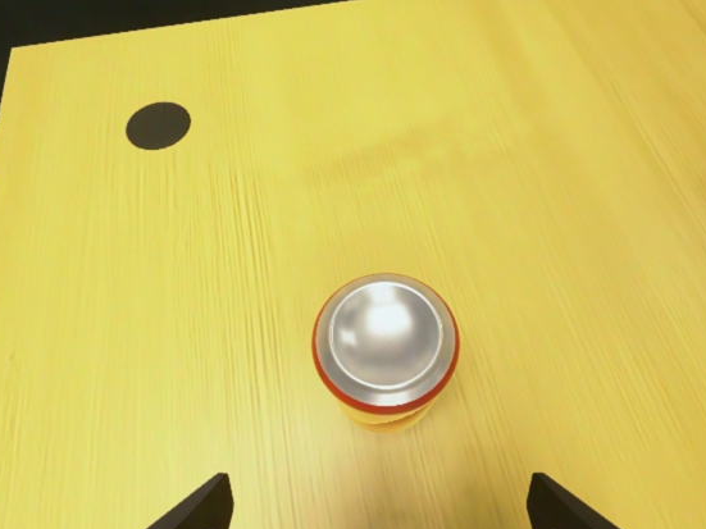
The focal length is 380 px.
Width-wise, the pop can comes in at 6.3 centimetres.
